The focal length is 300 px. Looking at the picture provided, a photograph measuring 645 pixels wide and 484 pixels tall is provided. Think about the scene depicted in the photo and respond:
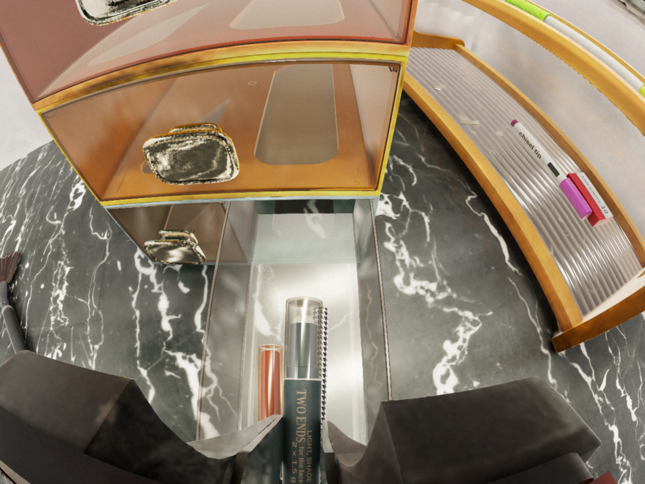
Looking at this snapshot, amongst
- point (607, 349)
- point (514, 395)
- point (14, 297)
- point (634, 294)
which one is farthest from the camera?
point (14, 297)

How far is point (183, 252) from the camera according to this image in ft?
0.547

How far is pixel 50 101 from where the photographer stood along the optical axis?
8.1 centimetres

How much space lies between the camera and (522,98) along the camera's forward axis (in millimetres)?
311

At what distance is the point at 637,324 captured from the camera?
16.9 cm

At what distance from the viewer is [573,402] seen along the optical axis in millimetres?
145

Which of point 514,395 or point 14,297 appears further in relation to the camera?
point 14,297

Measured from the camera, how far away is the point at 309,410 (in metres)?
0.111

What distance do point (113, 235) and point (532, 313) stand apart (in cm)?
35.8

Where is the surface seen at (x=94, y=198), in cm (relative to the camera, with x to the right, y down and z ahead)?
(-24.0, -4.6, 24.9)

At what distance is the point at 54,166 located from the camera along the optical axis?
11.23 inches

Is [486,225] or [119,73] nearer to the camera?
[119,73]

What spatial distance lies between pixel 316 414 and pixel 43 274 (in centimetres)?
28.7

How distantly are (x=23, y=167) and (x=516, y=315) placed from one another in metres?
0.655

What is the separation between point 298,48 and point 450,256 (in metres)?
0.184

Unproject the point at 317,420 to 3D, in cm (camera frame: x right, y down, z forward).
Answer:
(-0.2, 7.6, 11.1)

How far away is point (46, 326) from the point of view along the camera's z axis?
17.4 centimetres
